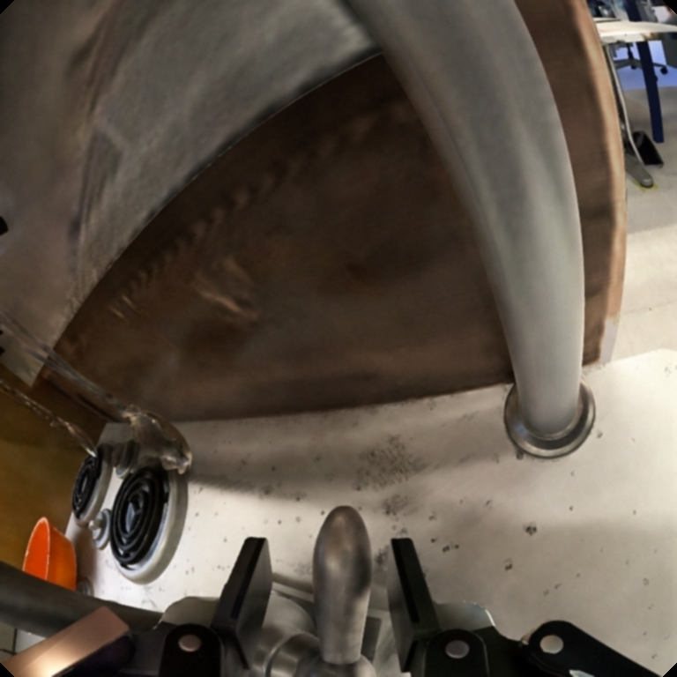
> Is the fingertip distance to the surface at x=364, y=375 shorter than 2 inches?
no
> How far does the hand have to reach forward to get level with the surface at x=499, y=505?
about 2.7 centimeters
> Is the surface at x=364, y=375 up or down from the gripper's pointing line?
up
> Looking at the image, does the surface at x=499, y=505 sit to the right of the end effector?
yes
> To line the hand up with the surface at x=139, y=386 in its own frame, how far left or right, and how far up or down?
17.1 centimeters left, 1.9 centimeters up
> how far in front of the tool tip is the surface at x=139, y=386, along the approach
about 16.1 centimeters
